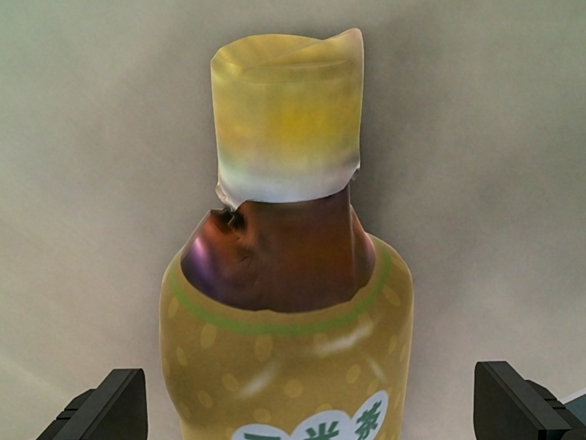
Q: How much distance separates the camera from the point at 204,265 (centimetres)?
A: Somewhere near 12.2 cm.
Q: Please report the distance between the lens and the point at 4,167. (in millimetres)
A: Roughly 159 mm.
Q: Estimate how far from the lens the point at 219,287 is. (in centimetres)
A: Looks like 11.9 cm.
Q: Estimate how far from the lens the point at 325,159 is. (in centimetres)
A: Depth: 10.9 cm.
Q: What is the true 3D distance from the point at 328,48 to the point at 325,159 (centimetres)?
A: I'd say 2.2 cm.
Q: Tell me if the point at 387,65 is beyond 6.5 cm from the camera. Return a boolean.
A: true
